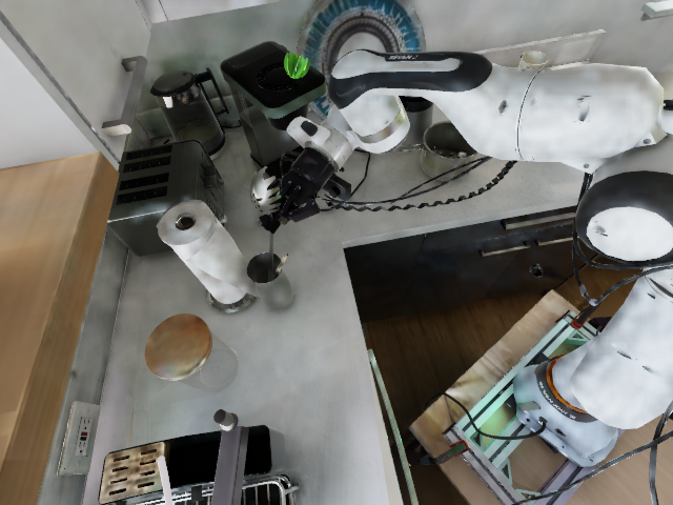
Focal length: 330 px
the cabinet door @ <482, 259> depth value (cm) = 125.8
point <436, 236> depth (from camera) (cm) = 104.7
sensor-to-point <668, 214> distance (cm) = 31.7
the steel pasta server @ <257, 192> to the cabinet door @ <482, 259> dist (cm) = 99.8
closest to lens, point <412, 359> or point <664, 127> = point <664, 127>
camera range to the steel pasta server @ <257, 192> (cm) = 53.9
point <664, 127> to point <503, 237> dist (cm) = 81.2
